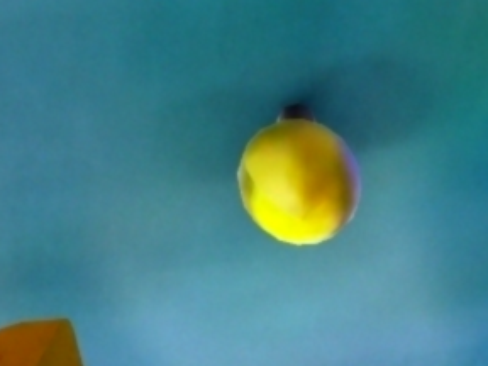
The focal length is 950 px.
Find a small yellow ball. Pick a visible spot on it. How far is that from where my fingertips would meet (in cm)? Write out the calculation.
Where the fingertips would meet: pixel (303, 333), depth ~ 9.2 cm
Small yellow ball: pixel (319, 195), depth ~ 15.0 cm
Forward = object depth - fingertip depth = 15.0 - 9.2 = 5.8 cm
Right of the fingertips ~ 0.3 cm
Down from the fingertips ~ -0.7 cm
Straight-line distance = sqrt(forward**2 + right**2 + down**2) = sqrt(5.8**2 + 0.3**2 + (-0.7)**2) = 5.8 cm
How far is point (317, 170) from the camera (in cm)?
15.1
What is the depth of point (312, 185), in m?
0.150
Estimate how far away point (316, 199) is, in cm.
15.0
